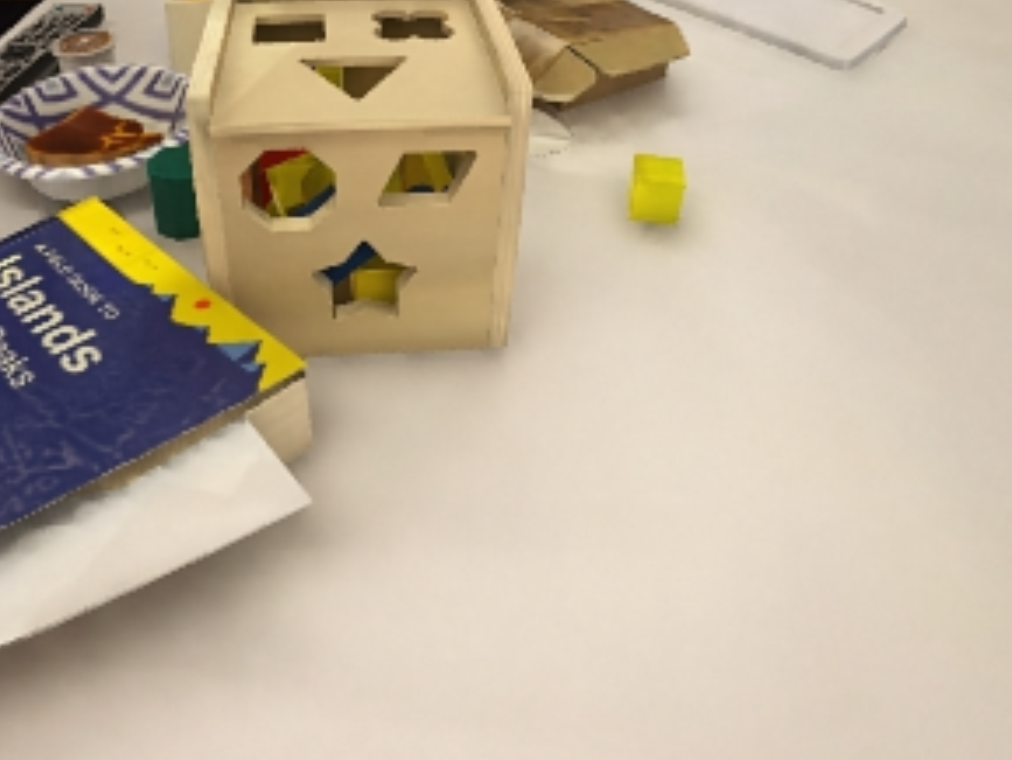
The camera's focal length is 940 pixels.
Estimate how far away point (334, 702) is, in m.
0.31
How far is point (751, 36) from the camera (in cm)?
78.6
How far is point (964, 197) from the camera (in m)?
0.59
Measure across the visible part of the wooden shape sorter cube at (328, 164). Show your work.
Real size ≈ 13.9 cm
Edges: (192, 164), (525, 164)
Size in the image = 525 - 192 = 333 px
